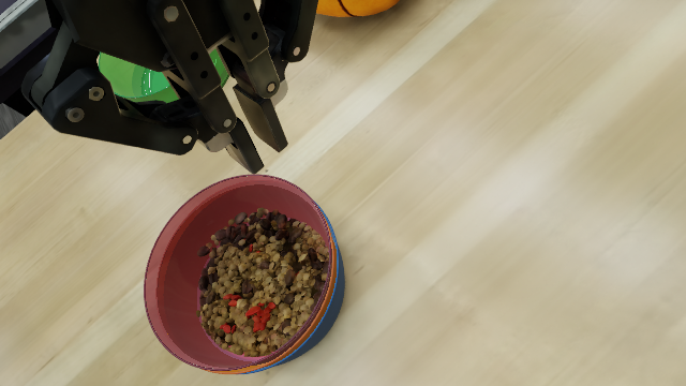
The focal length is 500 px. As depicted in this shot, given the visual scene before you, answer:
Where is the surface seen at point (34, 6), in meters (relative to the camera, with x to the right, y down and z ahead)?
(-0.407, -0.246, 0.667)

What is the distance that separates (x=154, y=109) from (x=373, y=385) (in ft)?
0.668

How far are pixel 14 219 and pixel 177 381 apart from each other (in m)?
0.246

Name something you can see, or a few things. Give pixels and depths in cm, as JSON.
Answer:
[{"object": "blue bowl", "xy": [313, 337], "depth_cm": 28.9}]

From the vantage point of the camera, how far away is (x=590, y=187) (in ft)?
1.026

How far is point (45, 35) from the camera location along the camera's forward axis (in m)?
0.718

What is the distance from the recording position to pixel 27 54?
71.6cm

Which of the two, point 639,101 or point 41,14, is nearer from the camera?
point 639,101

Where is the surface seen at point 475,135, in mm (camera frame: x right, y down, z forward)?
(92, -40, 352)

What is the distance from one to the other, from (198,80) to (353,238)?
18.7 centimetres

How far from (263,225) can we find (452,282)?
127 mm

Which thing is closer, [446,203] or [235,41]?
[235,41]

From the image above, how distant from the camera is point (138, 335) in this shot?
37.3 cm

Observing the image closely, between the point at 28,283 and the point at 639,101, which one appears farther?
the point at 28,283

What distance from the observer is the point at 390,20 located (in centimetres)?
41.9

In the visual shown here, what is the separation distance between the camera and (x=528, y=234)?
1.027 feet

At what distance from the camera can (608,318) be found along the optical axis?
0.281m

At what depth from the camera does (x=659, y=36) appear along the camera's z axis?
338mm
